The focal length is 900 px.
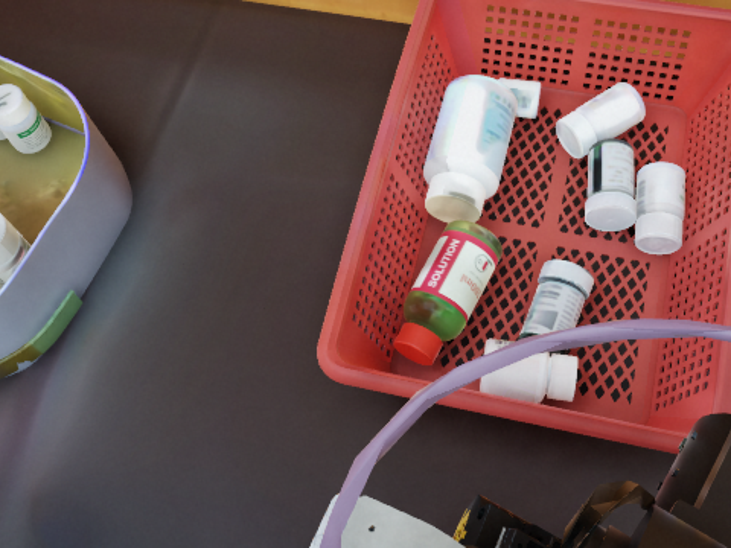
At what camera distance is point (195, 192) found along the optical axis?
0.654 m

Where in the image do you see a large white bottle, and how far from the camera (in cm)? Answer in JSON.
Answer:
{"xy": [475, 113], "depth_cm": 59.2}

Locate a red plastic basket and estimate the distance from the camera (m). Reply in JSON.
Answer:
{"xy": [701, 78], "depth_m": 0.614}

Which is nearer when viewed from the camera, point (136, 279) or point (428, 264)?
point (428, 264)

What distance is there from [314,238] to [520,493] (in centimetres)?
22.1

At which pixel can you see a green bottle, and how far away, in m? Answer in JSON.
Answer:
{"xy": [445, 280], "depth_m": 0.553}

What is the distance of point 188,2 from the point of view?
2.408 feet

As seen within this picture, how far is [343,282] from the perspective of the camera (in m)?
0.522

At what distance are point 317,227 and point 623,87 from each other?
232mm

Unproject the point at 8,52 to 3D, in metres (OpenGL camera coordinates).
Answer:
(-0.284, 0.176, -0.729)

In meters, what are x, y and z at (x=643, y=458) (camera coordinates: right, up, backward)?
(0.167, -0.111, -0.539)

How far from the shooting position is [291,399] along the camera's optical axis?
1.897ft

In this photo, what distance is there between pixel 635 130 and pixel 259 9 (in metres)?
0.309

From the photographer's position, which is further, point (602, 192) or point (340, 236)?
point (340, 236)

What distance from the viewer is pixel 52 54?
0.724 metres

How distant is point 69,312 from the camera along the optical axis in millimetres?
611

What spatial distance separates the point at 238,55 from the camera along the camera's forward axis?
70.5 cm

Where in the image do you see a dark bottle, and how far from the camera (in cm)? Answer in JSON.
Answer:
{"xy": [609, 184], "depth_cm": 58.1}

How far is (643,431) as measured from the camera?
18.37 inches

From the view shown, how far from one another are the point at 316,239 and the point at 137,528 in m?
0.219

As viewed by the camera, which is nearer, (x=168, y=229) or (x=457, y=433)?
(x=457, y=433)
